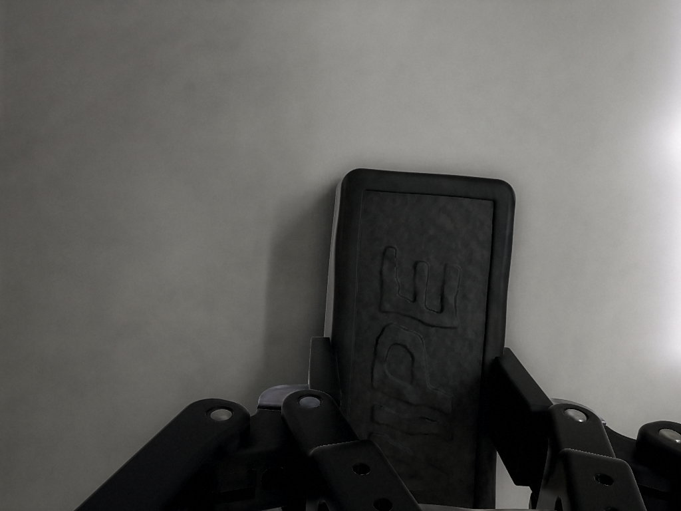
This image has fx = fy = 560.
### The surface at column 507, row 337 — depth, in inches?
7.4 inches

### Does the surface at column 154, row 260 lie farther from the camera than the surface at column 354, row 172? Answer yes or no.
Yes

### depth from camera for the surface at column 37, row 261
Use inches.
7.3 inches

